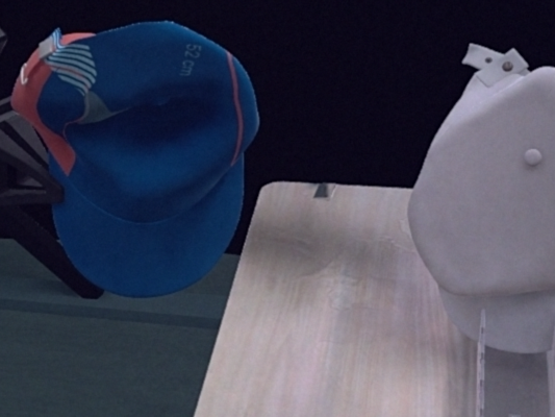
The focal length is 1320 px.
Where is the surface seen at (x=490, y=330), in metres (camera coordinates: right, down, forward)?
(0.192, 0.110, 1.194)

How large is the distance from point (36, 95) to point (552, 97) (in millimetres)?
439

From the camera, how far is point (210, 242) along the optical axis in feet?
3.51

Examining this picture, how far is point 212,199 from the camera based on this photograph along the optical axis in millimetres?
1047

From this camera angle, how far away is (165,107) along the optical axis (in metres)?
1.00

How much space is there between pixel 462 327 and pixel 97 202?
0.37 metres

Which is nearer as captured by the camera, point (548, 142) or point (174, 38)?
point (174, 38)

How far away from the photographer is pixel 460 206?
114.9 centimetres

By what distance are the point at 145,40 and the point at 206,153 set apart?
0.11m

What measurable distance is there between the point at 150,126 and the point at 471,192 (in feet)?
0.99

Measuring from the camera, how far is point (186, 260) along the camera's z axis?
3.496 feet

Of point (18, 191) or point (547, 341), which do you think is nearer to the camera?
point (18, 191)

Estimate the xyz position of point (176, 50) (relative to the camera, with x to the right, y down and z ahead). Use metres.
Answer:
(-0.071, -0.112, 0.936)

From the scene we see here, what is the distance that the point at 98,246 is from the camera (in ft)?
3.45

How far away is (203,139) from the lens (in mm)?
991

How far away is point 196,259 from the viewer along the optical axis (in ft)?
3.51

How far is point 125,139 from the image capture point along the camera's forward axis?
1.01 metres

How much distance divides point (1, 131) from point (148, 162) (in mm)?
129

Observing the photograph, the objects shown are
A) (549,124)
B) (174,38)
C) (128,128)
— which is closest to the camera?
(174,38)

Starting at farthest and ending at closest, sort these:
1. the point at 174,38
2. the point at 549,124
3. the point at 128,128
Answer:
1. the point at 549,124
2. the point at 128,128
3. the point at 174,38

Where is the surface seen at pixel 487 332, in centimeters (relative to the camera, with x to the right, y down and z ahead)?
(19.0, 11.1, 119.6)

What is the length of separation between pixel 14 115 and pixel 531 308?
0.48 metres

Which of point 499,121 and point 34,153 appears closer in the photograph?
point 34,153
